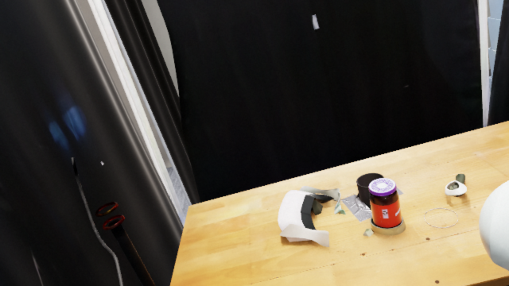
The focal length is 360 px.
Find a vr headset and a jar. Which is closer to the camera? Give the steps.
Vr headset: at (301, 204), depth: about 102.7 cm
Jar: at (382, 212), depth: about 90.5 cm
Comparison: 90.5 < 102.7
Closer: jar
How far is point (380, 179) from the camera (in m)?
0.932
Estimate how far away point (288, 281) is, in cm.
89.0
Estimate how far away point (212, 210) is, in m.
1.270
